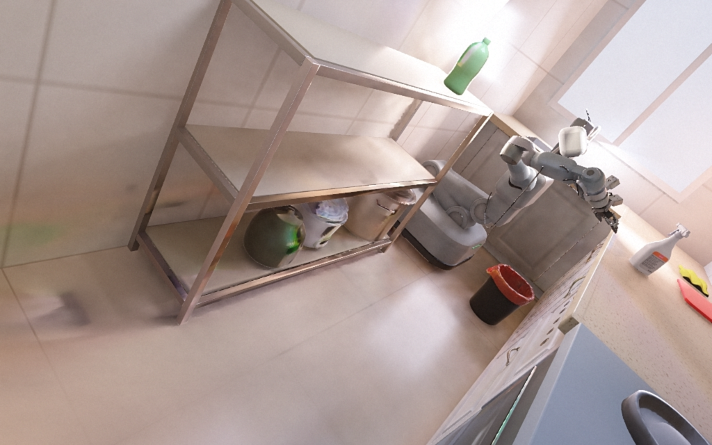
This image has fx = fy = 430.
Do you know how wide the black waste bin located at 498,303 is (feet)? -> About 0.7 ft.
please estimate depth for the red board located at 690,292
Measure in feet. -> About 6.4 ft.
